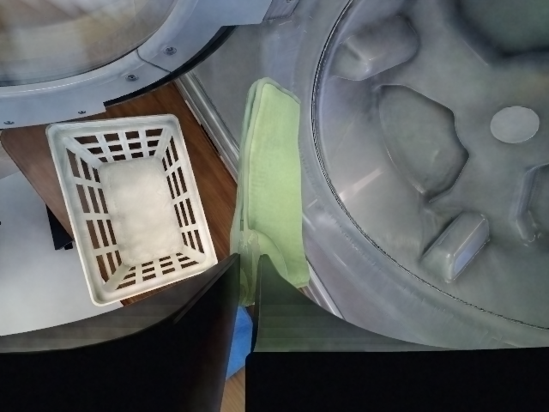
Prompt: distance from camera to the white basket at [142, 239], in inches?
Response: The camera sees the white basket at [142, 239] at a depth of 11.0 inches.

Prompt: Whats the length of the white basket at [142, 239]
In inches, please.
Response: In the real world, the longest dimension of the white basket at [142, 239] is about 5.9 inches.

Prompt: Estimate how far the white basket at [142, 239] lies from the green cloth at [265, 142] in the physical scene. In inches, please.
Response: A string stretched from the green cloth at [265, 142] to the white basket at [142, 239] would measure 8.4 inches.

Prompt: What's the range from the camera to the green cloth at [265, 142], in inches?
Response: From where the picture was taken, the green cloth at [265, 142] is about 5.0 inches away.

